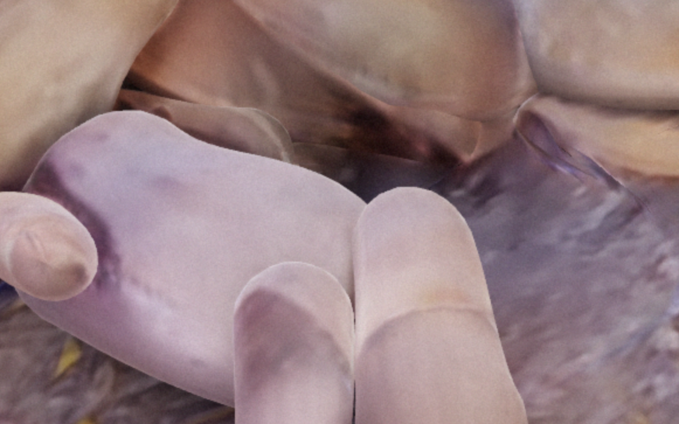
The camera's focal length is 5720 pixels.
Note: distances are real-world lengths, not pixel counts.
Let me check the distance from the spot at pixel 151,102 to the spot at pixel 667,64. About 0.40 meters apart.
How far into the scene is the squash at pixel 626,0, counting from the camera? Close to 3.87 meters.
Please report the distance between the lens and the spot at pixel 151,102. It's 4.04 meters away.
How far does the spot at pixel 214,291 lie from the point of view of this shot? Roughly 3.79 meters from the viewpoint.
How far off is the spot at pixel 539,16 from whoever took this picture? It's about 3.92 meters away.
